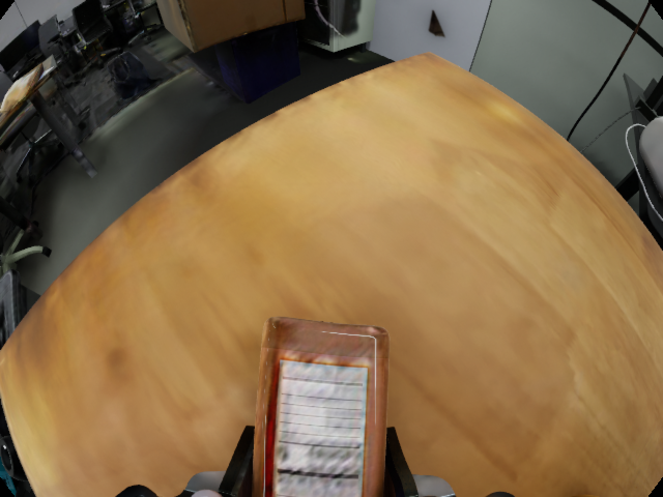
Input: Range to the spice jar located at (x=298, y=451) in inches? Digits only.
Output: 2.6
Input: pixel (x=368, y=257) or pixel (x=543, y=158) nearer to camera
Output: pixel (x=368, y=257)
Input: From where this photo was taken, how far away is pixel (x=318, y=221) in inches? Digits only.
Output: 6.3
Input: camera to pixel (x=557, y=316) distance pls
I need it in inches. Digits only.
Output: 5.1
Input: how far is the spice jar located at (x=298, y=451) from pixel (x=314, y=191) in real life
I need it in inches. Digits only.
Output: 5.5
